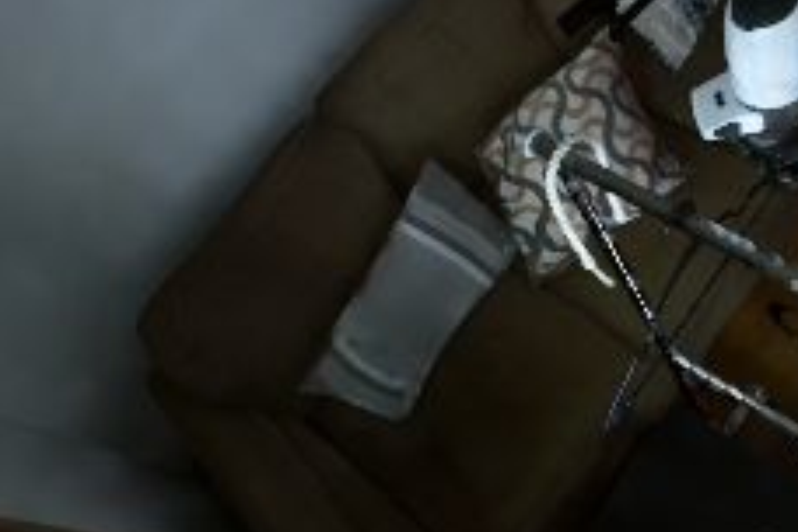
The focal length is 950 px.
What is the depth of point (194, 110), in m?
2.28
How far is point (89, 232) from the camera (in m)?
2.21
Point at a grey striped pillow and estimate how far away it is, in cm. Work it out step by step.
Pixel: (435, 232)
Edge pixels: (358, 405), (475, 199)
Size in the image = sqrt((475 - 358)**2 + (405 - 199)**2) = 237 px
Physical size ~ 58.0 cm
Depth = focal length * physical size / size in the image = 950 * 58.0 / 237 = 232.5 cm
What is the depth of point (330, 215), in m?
2.27
